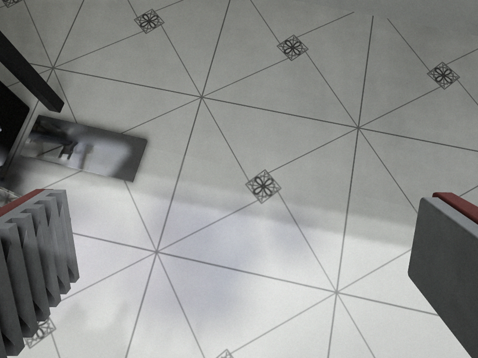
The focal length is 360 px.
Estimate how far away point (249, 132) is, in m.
1.036
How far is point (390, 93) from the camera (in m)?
1.079
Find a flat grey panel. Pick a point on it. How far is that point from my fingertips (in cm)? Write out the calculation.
Where the fingertips would meet: pixel (243, 235), depth ≈ 7.4 cm
Flat grey panel: pixel (89, 140), depth ≈ 101.1 cm
Ahead = object depth − fingertip depth = 101.1 − 7.4 = 93.7 cm
Right of the fingertips ≈ -43.3 cm
Down from the fingertips ≈ -13.5 cm
Straight-line distance = √(ahead² + right² + down²) = √(93.7² + (-43.3)² + (-13.5)²) = 104.1 cm
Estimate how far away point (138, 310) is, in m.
0.884
